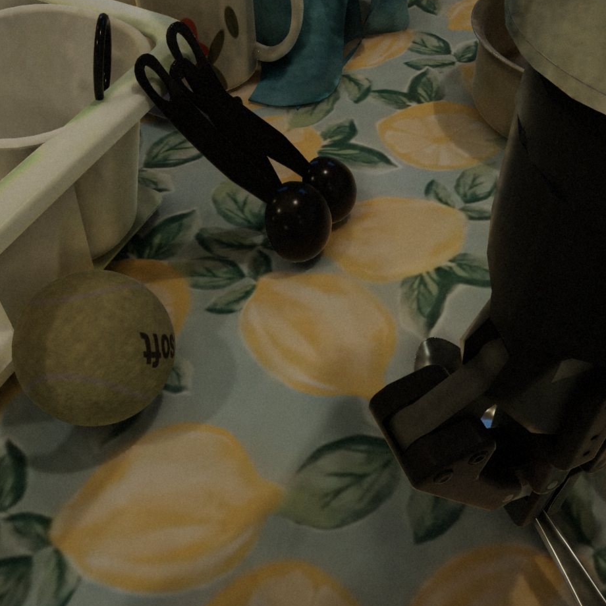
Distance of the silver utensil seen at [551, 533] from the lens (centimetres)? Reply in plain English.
The silver utensil seen at [551, 533] sits 22.8 cm from the camera.
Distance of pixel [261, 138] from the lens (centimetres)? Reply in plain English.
Pixel [261, 138] sits 31.7 cm from the camera.
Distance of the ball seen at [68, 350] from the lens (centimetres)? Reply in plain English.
The ball seen at [68, 350] sits 23.6 cm from the camera.
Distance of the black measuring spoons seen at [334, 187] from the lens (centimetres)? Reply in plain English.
The black measuring spoons seen at [334, 187] sits 34.4 cm from the camera.
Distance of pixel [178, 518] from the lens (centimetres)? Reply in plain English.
Pixel [178, 518] sits 25.6 cm from the camera.
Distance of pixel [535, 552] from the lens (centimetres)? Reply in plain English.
Pixel [535, 552] sits 24.4 cm from the camera.
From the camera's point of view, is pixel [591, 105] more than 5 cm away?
Yes
